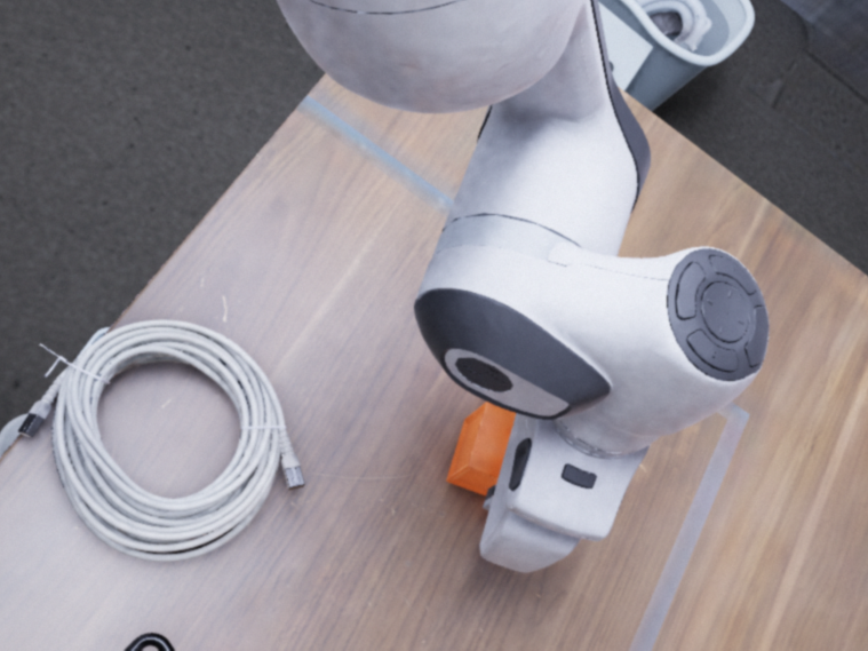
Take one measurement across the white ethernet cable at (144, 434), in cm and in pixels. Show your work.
Actual span: about 15.0 cm
Endpoints: (65, 491), (252, 358)
Apparent span = sqrt((252 - 65)^2 + (491 - 358)^2) = 229 px
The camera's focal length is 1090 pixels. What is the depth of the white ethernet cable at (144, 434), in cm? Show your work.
Depth = focal length * actual span / apparent span = 1090 * 15.0 / 229 = 71.4 cm
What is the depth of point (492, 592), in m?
0.817
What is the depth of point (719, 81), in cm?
228.4
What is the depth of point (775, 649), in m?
0.897
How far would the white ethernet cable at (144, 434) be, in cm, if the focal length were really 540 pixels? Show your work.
Depth = focal length * actual span / apparent span = 540 * 15.0 / 229 = 35.4 cm
